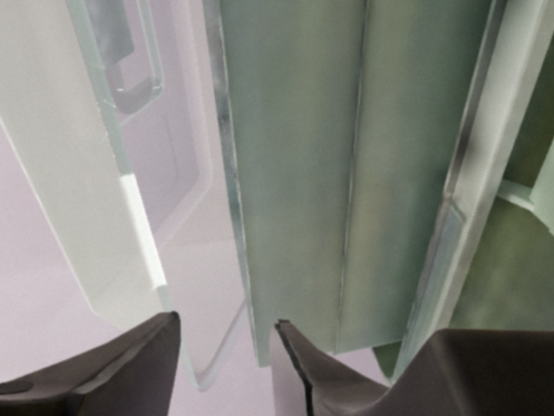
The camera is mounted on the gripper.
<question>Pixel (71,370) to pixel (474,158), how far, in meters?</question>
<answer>I get 0.138 m.</answer>
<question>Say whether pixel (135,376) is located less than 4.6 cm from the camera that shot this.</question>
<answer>Nope</answer>
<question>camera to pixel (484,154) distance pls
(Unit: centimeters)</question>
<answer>Close to 15.0 cm.</answer>
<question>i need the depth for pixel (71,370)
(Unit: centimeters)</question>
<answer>Looks like 7.6 cm.</answer>
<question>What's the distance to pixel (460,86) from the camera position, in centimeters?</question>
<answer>Approximately 17.1 cm.</answer>
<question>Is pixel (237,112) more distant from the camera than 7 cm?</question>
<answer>Yep</answer>
